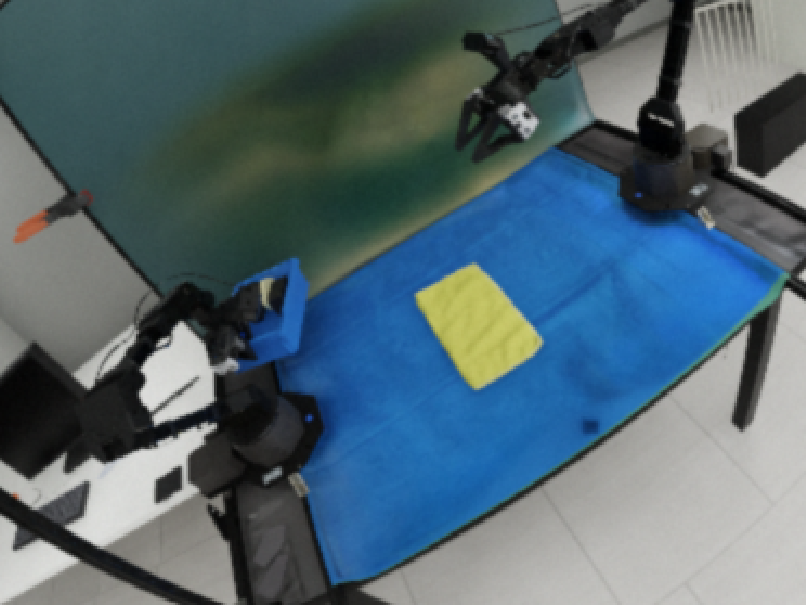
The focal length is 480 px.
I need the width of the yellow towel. 15.1cm.
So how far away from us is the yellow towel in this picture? 87.3cm.
